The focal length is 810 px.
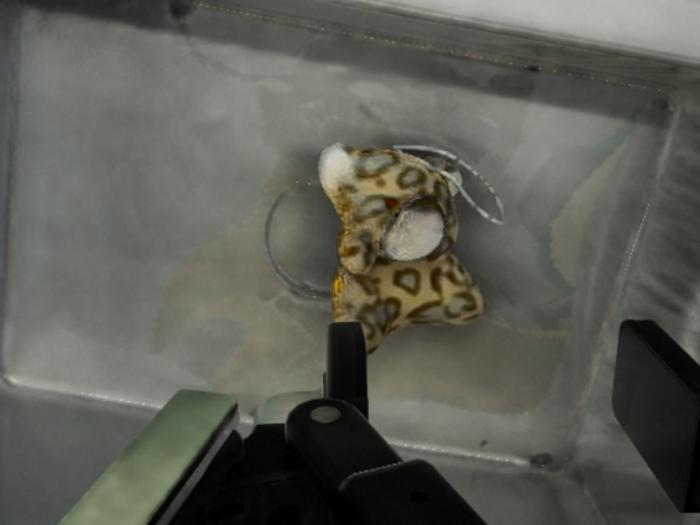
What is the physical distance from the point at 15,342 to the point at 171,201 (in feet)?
0.25

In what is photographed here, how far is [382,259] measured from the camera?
249 millimetres

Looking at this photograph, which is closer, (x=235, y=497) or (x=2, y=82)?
(x=235, y=497)

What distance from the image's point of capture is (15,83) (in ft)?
0.82

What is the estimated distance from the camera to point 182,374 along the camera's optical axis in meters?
0.28

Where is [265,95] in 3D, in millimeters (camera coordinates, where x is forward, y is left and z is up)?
(253, 27, 52)

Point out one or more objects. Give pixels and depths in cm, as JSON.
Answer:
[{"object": "leopard print plush toy", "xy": [428, 289], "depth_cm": 25.3}]

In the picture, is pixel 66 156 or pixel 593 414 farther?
pixel 593 414

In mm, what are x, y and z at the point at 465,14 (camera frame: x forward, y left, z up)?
(182, -26, 56)

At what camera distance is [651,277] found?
26.2 cm

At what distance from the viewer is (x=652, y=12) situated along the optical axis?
18.3 centimetres

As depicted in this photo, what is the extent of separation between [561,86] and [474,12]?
3.23 inches

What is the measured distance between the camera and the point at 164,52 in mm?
248

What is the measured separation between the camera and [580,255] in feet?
0.90

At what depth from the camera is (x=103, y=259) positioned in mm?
269

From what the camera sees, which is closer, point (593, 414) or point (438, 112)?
point (438, 112)

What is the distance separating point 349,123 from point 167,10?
0.214 feet

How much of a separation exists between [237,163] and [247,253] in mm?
30
